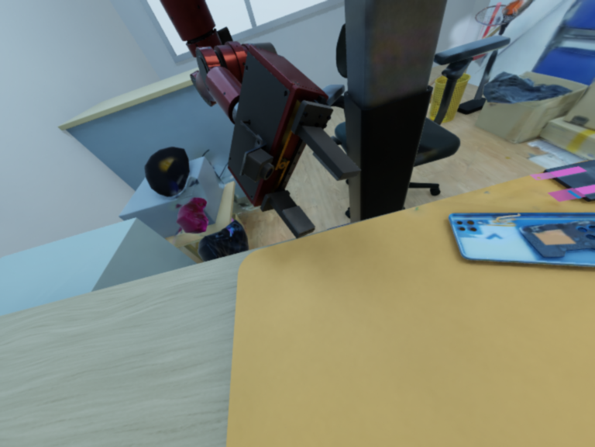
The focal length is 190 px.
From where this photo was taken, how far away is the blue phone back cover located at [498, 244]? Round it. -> roughly 23 centimetres
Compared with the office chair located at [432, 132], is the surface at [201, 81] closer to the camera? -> yes
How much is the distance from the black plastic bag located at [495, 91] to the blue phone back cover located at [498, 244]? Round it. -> roughly 185 centimetres
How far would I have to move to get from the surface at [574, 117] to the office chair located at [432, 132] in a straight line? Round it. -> roughly 109 centimetres
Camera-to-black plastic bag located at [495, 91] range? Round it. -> roughly 134 centimetres
